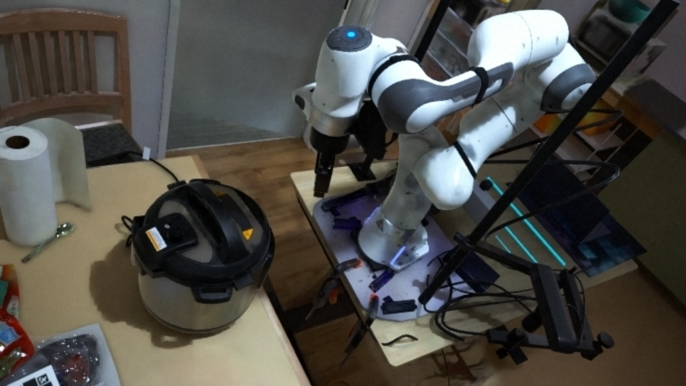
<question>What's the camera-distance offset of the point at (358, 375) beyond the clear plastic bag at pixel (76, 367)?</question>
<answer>1.08 metres</answer>
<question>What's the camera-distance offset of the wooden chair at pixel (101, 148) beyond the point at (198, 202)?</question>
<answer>0.75 metres</answer>
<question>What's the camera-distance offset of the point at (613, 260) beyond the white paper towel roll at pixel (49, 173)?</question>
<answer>0.73 metres</answer>
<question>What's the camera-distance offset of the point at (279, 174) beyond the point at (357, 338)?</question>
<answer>1.43 metres</answer>
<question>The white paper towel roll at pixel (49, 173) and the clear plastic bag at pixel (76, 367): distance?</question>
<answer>0.41 metres</answer>
